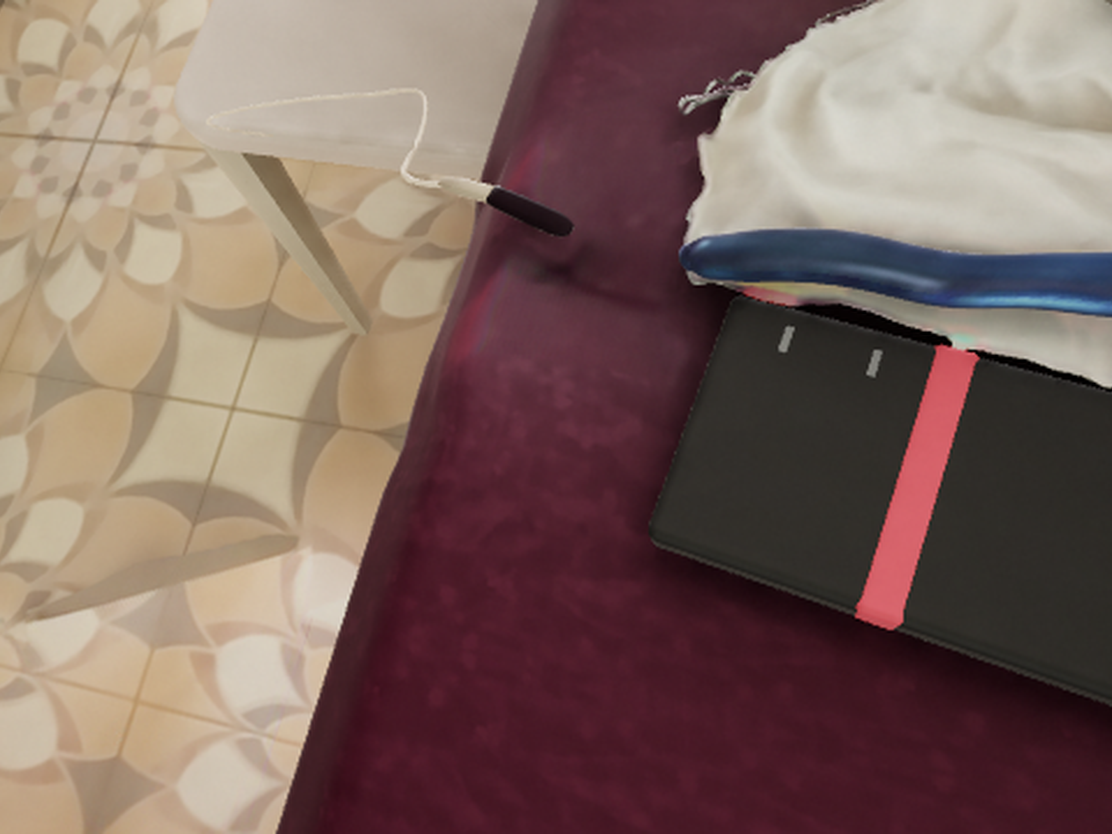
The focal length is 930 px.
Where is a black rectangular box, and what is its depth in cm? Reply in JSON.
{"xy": [1083, 510], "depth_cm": 20.7}
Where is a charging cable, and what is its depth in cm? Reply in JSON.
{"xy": [494, 198], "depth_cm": 27.4}
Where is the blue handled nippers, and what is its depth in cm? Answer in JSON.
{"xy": [856, 265], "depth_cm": 22.3}
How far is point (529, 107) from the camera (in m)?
0.296
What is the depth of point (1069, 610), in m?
0.201
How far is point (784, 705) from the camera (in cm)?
21.9
